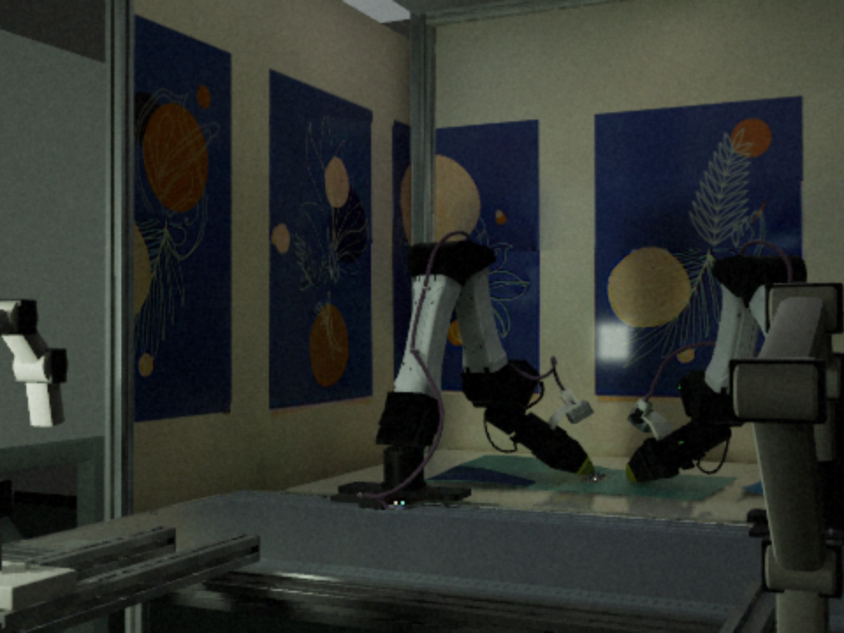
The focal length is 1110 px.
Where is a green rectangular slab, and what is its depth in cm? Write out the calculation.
Position in the image: (563, 480)
Edges: (453, 467), (722, 487)
Span in the image = √((722 − 453)² + (487 − 467)²) = 270 px
Physical span ≈ 48.8 cm
Distance from the camera = focal length × physical span ÷ span in the image = 1110 × 48.8 ÷ 270 = 200.6 cm
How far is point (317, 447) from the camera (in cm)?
212.0
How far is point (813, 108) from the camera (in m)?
2.201
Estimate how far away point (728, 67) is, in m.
2.273
